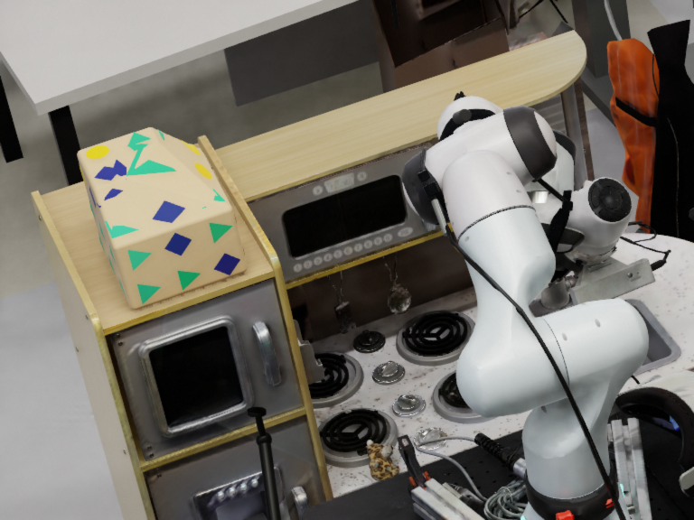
(1) Given the hanging spatula at (338, 308) and the point at (426, 54), return the one closer to the camera.
Solution: The hanging spatula at (338, 308).
(2) What distance separates the hanging utensil at (399, 294) from the camera? Use feet.
Solution: Roughly 14.8 ft.
(3) Does the leopard print doll at (385, 464) lie beyond 10 ft of the camera? Yes or no?
Solution: Yes.
(4) How far into the scene is the grey cable at (514, 496), counting from the camera? Use feet.
Solution: Roughly 12.9 ft.
(5) In terms of depth, which comes first from the camera: the toy appliance door at (179, 367) or the point at (17, 365)?
Solution: The toy appliance door at (179, 367).
